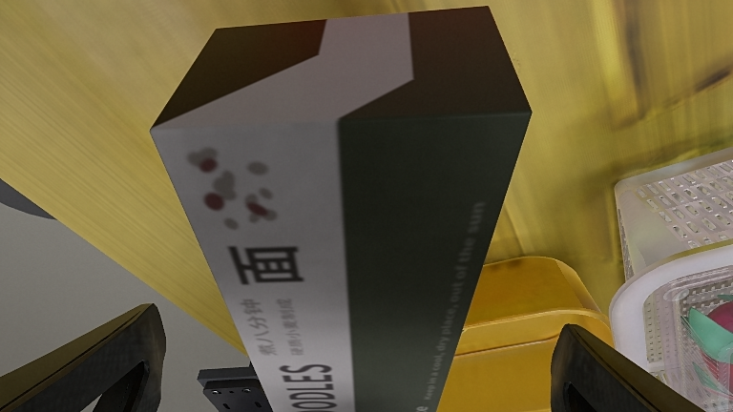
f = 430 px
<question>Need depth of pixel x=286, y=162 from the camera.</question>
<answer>About 7.4 centimeters.</answer>
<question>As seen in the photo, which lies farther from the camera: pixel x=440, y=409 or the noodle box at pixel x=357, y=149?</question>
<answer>Pixel x=440, y=409.</answer>
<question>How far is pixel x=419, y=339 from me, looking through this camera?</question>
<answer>About 11.8 centimeters.</answer>
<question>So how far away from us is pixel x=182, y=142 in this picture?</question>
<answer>About 7.1 centimeters.</answer>
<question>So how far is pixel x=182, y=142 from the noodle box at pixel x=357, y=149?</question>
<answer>About 2.9 centimeters.</answer>
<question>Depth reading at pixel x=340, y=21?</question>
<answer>About 9.4 centimeters.</answer>
